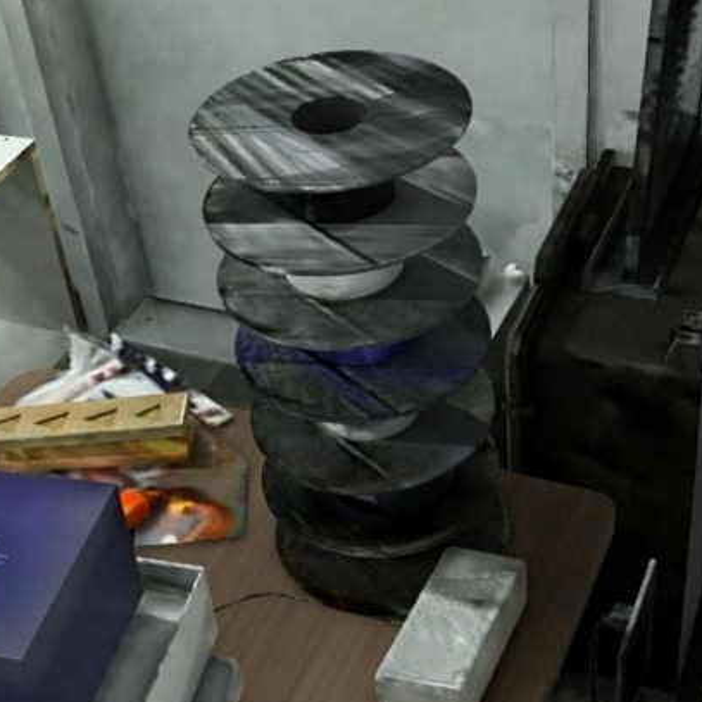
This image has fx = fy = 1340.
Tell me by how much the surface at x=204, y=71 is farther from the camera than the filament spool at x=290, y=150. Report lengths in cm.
142.9
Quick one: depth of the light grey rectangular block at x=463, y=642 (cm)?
100.8
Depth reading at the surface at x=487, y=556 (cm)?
107.5
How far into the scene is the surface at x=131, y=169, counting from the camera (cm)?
255.2
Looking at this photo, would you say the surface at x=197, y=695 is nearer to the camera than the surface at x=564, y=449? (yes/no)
Yes
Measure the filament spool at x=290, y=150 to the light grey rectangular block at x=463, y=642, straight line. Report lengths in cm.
39.0
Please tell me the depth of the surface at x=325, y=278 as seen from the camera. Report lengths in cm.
98.0
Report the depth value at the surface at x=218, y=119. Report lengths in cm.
94.8
